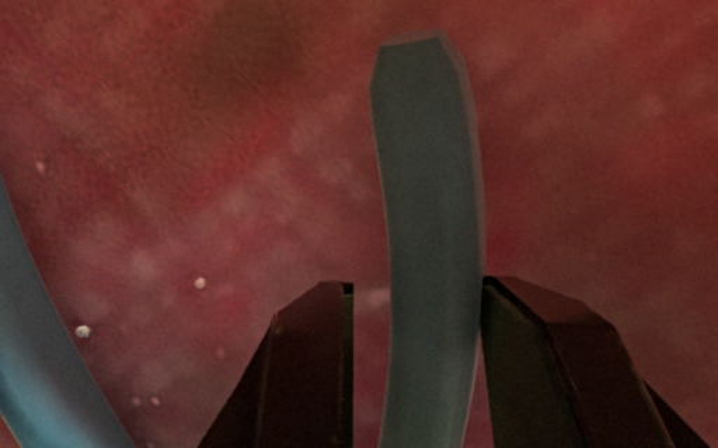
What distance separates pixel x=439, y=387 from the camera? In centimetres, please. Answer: 10.8 cm
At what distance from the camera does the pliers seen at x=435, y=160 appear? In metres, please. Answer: 0.096 m
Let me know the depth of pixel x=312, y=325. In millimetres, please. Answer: 85 mm
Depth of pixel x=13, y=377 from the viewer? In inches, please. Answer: 5.1 in
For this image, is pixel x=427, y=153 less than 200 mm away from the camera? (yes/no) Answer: Yes
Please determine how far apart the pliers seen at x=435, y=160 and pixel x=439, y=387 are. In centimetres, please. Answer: 3.2 cm
